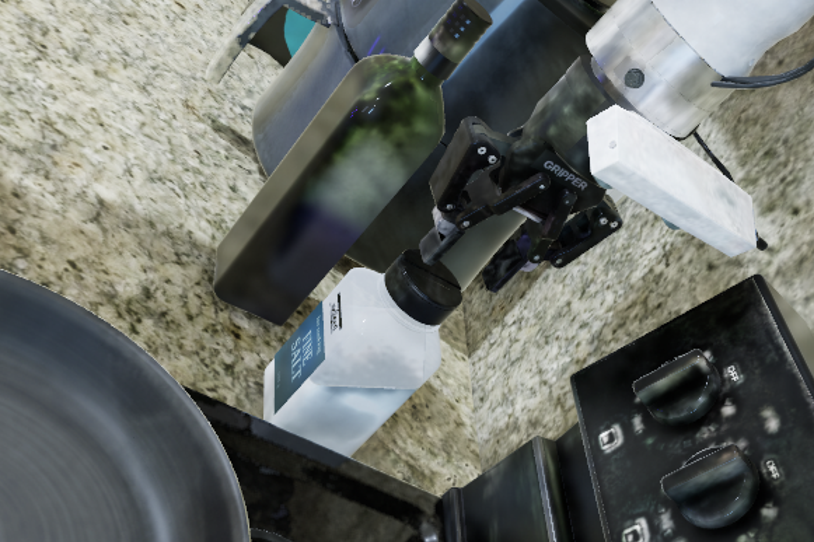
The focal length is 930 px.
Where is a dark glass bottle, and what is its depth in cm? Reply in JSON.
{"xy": [387, 112], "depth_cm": 66.6}
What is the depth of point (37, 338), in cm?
50.2
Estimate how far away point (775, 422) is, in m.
0.51
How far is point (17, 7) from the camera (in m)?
0.83
